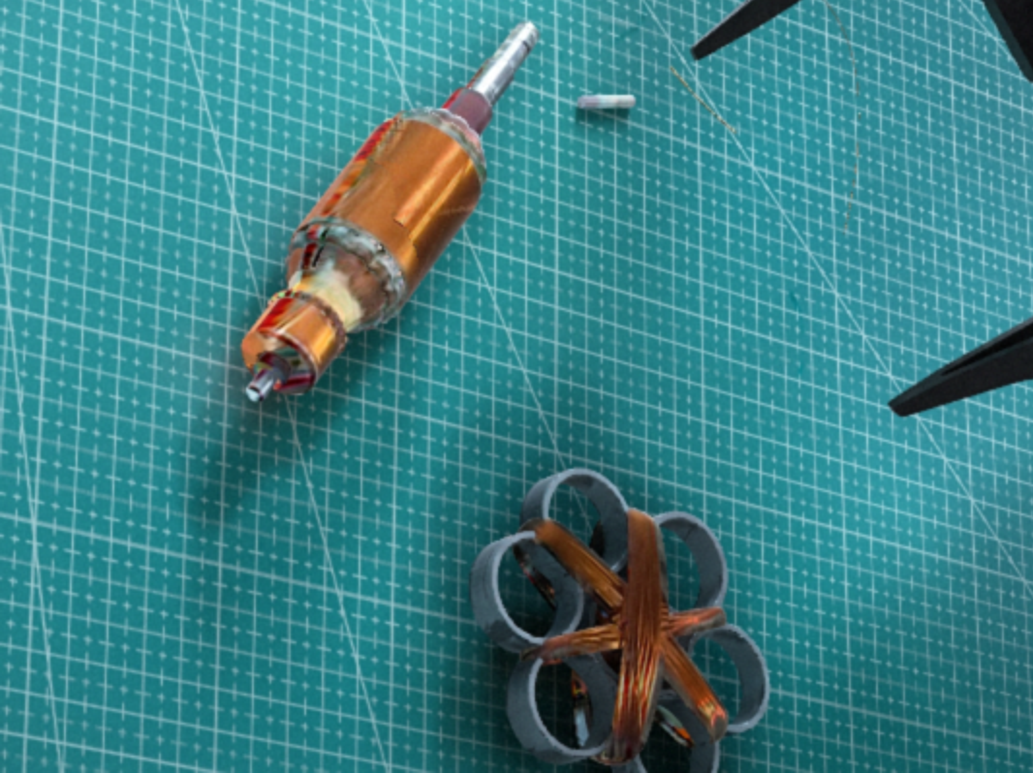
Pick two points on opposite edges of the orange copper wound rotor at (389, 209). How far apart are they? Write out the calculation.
Actual size ≈ 3.1 cm
Endpoints: (341, 173), (443, 250)
Size in the image = √((443 - 341)² + (250 - 173)²) = 128 px
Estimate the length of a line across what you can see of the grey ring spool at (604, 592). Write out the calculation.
Actual size ≈ 6.8 cm
Endpoints: (563, 470), (650, 730)
Size in the image = √((650 - 563)² + (730 - 470)²) = 274 px
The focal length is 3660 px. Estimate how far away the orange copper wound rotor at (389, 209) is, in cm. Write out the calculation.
Depth = focal length · actual size / size in the image = 3660 · 3.1 / 128 = 88.6 cm
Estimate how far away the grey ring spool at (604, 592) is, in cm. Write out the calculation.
Depth = focal length · actual size / size in the image = 3660 · 6.8 / 274 = 90.8 cm
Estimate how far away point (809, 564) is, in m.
0.976
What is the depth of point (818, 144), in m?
1.027
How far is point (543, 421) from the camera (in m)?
0.930
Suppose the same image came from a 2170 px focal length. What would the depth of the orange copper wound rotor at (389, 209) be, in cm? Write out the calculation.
Depth = focal length · actual size / size in the image = 2170 · 3.1 / 128 = 52.6 cm
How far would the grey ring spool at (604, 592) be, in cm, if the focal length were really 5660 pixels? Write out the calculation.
Depth = focal length · actual size / size in the image = 5660 · 6.8 / 274 = 140.5 cm
